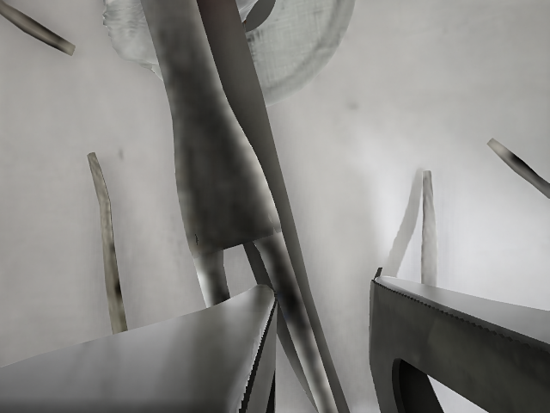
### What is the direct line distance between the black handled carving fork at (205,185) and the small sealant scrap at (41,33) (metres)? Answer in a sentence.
The distance separating the black handled carving fork at (205,185) and the small sealant scrap at (41,33) is roughly 0.063 meters.

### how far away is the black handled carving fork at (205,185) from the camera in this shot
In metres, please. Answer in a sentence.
From where the picture was taken, the black handled carving fork at (205,185) is about 0.092 meters away.

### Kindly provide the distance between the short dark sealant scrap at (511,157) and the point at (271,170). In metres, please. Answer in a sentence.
The Euclidean distance from the short dark sealant scrap at (511,157) to the point at (271,170) measures 0.054 meters.

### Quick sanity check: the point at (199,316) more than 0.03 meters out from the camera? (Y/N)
Y

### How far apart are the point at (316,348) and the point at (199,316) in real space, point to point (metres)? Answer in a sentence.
The real-world distance between the point at (316,348) and the point at (199,316) is approximately 0.052 meters.

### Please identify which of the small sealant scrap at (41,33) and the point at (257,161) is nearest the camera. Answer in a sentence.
Of the small sealant scrap at (41,33) and the point at (257,161), the camera is closer to the point at (257,161).

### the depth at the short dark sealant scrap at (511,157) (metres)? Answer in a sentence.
From the look of it, the short dark sealant scrap at (511,157) is 0.107 meters from the camera.

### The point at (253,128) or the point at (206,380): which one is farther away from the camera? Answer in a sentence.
Of the point at (253,128) and the point at (206,380), the one with the larger depth is the point at (253,128).

